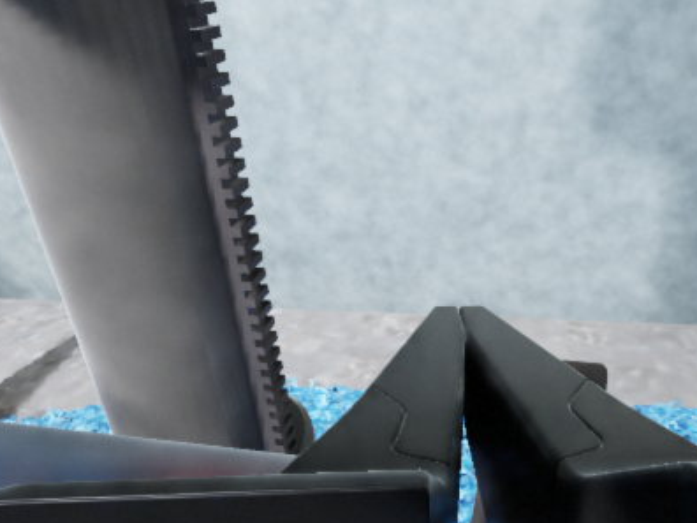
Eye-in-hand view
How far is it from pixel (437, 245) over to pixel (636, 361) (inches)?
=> Pixel (636, 361) lies at a distance from pixel (437, 245) of about 18.8 in.
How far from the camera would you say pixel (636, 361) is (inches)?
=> Pixel (636, 361) sits 46.7 in from the camera.
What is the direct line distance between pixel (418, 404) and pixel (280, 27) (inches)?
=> The distance separating pixel (418, 404) and pixel (280, 27) is roughly 48.6 in.
